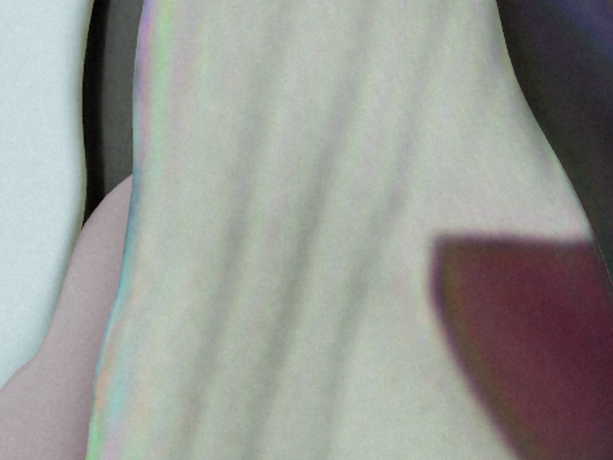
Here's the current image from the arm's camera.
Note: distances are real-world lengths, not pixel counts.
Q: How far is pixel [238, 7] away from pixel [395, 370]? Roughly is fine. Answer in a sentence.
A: The real-world distance between pixel [238, 7] and pixel [395, 370] is approximately 2 inches.
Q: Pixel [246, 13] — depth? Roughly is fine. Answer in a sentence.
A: By my estimate, pixel [246, 13] is 4 inches from the camera.
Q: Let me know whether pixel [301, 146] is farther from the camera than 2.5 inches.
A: Yes.
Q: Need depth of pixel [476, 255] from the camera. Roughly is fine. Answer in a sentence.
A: Measured from the camera, pixel [476, 255] is 4 inches away.
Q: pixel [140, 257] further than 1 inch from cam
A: Yes.
